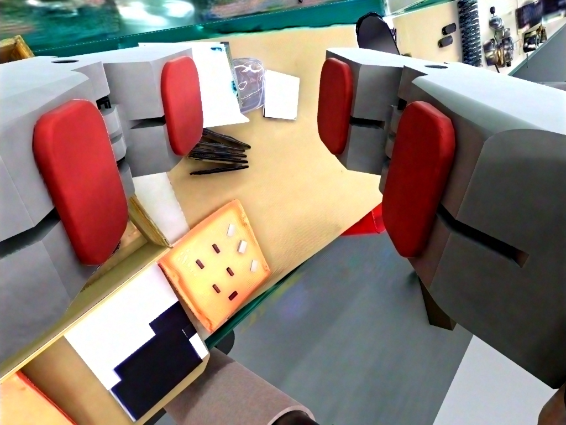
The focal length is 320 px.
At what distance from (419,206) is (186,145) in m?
0.084

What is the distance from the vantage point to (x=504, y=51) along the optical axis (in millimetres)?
1501

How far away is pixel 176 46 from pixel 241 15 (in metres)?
0.497

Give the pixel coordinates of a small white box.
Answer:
[280, 95]

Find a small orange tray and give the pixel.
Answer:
(224, 282)

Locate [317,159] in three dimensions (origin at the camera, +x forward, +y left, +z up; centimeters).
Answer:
(66.3, -7.1, 11.0)

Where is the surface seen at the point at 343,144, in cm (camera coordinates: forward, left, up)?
(11.1, -2.1, 2.3)

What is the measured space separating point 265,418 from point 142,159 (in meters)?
0.509

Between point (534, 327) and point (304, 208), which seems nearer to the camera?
point (534, 327)

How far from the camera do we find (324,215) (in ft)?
2.239

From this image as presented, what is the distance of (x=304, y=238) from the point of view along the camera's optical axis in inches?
25.34

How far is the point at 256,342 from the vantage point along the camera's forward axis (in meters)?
1.543

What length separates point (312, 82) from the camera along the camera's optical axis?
64.6 cm

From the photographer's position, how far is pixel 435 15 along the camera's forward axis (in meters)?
1.015

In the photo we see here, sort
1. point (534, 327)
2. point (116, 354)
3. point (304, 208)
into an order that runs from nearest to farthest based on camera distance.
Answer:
point (534, 327) < point (116, 354) < point (304, 208)

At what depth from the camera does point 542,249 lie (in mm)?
45

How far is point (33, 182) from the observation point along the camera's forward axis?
5.0 cm

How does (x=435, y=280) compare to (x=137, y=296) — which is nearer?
(x=435, y=280)

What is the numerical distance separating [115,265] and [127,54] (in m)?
0.364
